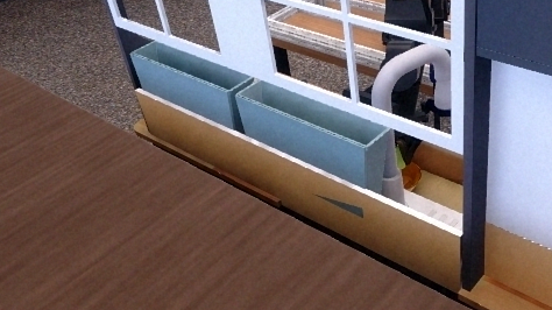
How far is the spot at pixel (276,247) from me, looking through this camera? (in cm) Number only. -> 70.4
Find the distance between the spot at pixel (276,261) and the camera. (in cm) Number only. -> 68.8
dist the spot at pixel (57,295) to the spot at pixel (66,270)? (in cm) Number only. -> 3.4
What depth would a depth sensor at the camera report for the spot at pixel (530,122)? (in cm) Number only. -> 61.8
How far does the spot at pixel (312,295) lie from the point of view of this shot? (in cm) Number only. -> 64.2
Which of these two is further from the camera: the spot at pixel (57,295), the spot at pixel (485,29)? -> spot at pixel (57,295)
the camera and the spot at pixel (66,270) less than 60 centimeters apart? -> no
